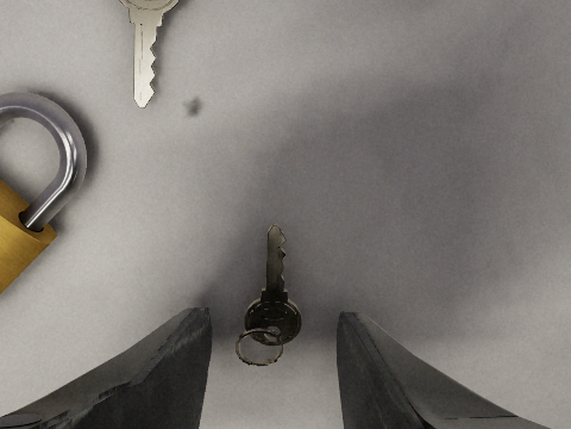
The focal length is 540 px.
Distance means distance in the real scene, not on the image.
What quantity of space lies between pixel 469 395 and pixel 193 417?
0.229 feet

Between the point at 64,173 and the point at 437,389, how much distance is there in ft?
0.31

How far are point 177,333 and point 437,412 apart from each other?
2.43 inches

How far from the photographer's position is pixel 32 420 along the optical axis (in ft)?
0.24

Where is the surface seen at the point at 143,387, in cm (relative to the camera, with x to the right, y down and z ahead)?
(-2.4, 2.9, 9.1)

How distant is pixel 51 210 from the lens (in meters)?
0.13

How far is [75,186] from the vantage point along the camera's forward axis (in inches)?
5.06

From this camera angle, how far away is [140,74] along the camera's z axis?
0.405 ft

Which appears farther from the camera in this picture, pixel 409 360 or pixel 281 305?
pixel 281 305

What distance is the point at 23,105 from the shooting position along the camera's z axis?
0.12 meters

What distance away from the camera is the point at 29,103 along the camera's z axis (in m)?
0.12

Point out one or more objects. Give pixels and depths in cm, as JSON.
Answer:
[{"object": "key", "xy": [289, 324], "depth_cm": 14.8}]

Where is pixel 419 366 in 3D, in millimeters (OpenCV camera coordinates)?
(25, 28, 100)

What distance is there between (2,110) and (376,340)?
99mm

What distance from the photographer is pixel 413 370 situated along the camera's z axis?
0.10 m

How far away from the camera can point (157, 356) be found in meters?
0.10
